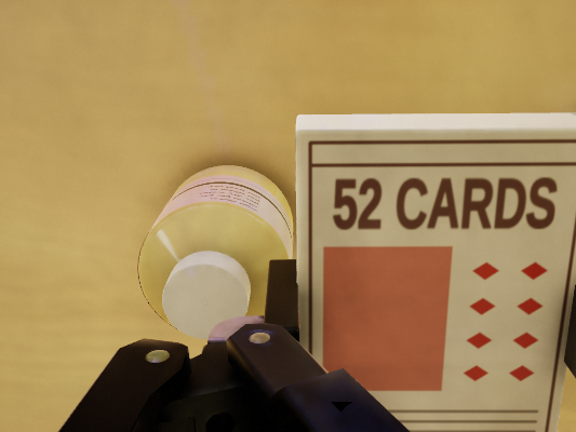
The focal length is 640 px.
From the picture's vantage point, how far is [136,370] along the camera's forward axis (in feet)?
0.360

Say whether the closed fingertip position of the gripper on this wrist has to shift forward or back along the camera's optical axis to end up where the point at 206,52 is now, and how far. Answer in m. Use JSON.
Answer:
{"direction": "forward", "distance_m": 0.085}

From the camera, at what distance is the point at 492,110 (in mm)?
260

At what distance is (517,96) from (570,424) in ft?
0.545

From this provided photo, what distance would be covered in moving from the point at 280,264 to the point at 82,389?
196 mm

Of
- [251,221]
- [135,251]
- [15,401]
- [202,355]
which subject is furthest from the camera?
[15,401]

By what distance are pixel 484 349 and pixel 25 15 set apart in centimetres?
21.2

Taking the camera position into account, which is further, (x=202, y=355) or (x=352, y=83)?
(x=352, y=83)

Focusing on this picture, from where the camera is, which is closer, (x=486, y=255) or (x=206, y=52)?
(x=486, y=255)

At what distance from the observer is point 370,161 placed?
13.8cm

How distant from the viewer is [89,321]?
29.9cm

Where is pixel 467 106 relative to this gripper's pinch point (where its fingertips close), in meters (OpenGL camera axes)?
(0.038, 0.063, -0.089)

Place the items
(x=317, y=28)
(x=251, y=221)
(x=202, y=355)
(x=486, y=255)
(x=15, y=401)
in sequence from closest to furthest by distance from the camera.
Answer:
(x=202, y=355) < (x=486, y=255) < (x=251, y=221) < (x=317, y=28) < (x=15, y=401)

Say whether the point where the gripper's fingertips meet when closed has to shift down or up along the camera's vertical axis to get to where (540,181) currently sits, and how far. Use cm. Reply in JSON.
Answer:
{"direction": "up", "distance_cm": 2.6}

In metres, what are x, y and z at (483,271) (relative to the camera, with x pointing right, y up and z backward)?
(0.045, -0.013, -0.145)

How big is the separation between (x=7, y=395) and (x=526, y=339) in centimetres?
26.0

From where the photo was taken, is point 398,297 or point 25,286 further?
point 25,286

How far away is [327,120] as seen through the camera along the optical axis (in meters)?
0.145

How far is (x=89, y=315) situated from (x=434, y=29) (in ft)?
0.648

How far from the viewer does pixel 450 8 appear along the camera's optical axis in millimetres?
247

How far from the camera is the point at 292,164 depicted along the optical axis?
0.887 ft

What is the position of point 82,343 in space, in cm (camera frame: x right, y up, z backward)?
(-9.7, -6.1, -30.3)

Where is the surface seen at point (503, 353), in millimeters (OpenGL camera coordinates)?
(51, -33, -152)

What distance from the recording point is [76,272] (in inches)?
11.43

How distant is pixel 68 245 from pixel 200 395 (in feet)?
0.631

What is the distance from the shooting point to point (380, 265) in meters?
0.146

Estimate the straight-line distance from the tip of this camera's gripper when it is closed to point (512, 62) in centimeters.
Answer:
12.7
